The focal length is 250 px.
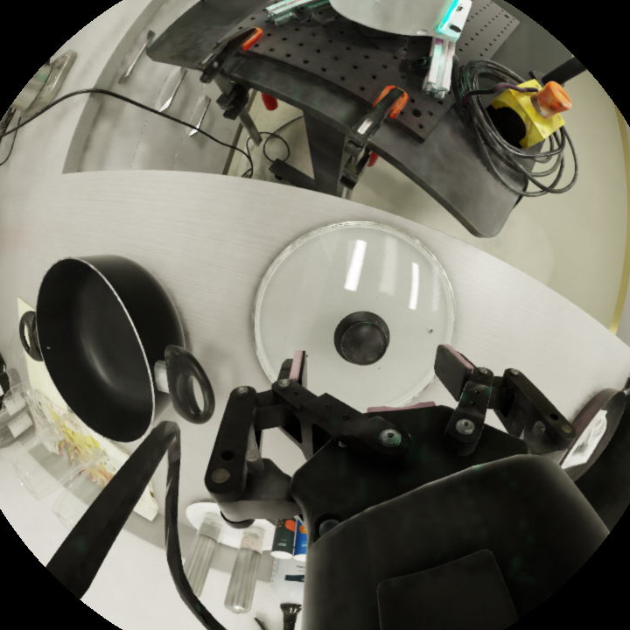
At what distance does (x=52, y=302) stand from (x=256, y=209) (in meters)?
0.330

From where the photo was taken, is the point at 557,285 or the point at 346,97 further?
the point at 557,285

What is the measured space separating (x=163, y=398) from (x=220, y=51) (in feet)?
1.306

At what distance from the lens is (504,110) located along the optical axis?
0.555 feet

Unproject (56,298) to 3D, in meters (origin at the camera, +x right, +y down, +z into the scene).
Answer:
(-0.374, -0.023, 0.230)

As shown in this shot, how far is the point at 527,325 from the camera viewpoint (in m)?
0.287

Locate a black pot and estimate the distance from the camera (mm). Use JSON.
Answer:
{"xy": [87, 311], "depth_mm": 294}

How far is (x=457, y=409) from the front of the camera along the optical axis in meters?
0.075

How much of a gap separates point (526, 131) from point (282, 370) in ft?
1.173

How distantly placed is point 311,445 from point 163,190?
13.18 inches

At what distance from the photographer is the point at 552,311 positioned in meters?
0.280

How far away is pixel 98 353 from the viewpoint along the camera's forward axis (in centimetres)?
31.4

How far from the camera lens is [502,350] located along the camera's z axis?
0.298m

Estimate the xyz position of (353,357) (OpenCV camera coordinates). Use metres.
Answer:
(0.038, 0.041, 0.244)

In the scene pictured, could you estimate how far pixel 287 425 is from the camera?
0.363 feet

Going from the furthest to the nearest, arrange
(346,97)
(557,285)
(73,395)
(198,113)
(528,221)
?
1. (557,285)
2. (528,221)
3. (198,113)
4. (73,395)
5. (346,97)

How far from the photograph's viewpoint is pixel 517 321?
0.940ft

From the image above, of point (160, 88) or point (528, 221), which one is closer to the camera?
point (160, 88)
